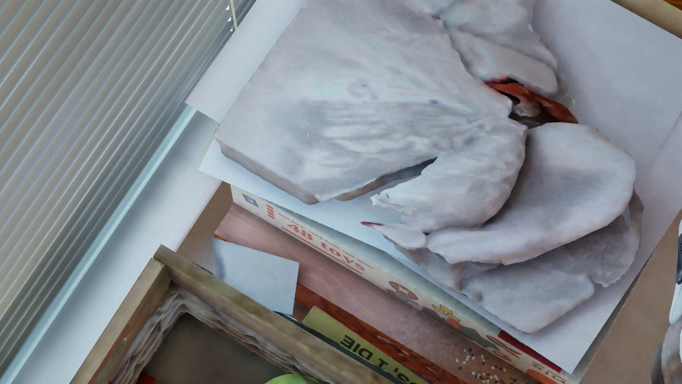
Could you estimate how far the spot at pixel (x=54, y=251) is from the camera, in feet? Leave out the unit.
3.8

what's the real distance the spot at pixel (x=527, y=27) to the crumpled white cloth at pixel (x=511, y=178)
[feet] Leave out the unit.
0.4

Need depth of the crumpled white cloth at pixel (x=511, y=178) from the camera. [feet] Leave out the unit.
3.8

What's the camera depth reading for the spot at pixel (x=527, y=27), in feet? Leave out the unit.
4.0

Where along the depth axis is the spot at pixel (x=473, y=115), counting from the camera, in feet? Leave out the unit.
3.8

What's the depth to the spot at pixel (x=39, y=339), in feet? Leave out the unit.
4.0

